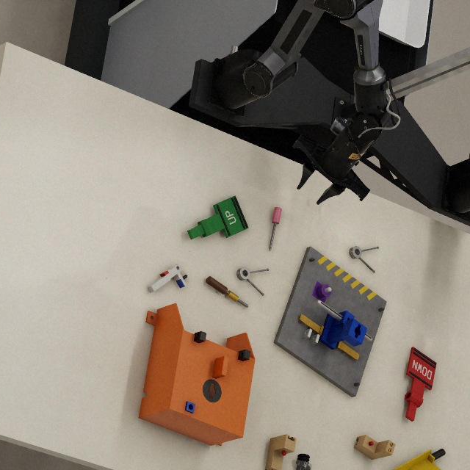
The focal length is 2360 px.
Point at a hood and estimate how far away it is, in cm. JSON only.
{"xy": [184, 396], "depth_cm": 412.1}
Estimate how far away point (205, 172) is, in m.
4.391
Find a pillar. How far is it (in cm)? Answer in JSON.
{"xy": [351, 335], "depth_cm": 438.0}
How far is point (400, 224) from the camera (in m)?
4.667
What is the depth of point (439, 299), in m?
4.685
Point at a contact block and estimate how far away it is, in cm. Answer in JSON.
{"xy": [386, 446], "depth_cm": 443.3}
